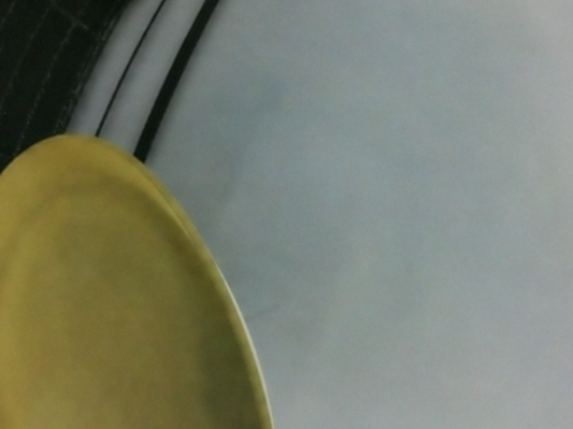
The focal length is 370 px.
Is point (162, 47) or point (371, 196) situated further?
point (162, 47)

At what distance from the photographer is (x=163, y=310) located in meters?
0.099

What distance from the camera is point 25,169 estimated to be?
0.394 ft

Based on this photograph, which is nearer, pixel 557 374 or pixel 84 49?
pixel 557 374

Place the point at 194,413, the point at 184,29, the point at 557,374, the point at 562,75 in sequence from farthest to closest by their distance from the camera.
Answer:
1. the point at 184,29
2. the point at 562,75
3. the point at 557,374
4. the point at 194,413

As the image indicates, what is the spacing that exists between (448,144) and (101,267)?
0.189 m

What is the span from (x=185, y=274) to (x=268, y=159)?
139mm

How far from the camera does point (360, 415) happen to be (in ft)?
0.609

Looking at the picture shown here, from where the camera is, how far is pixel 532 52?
192mm

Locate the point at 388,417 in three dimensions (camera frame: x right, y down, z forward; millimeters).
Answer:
(59, 115, 181)

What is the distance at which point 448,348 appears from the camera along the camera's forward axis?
18.0cm

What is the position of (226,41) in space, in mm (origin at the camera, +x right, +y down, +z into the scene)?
(-44, -129, 250)

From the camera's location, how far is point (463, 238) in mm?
189

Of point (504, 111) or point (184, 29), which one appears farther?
point (184, 29)

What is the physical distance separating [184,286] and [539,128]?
21.7 centimetres

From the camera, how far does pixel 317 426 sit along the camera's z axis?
190 millimetres

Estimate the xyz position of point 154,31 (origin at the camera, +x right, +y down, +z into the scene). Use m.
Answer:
(-0.111, -0.156, 0.272)

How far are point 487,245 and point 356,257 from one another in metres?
0.076

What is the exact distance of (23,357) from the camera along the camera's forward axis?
0.415 feet

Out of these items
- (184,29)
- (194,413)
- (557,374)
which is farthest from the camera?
(184,29)

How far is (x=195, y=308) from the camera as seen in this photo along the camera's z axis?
94 mm

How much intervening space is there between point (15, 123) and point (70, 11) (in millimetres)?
107

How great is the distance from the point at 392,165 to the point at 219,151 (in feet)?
0.360
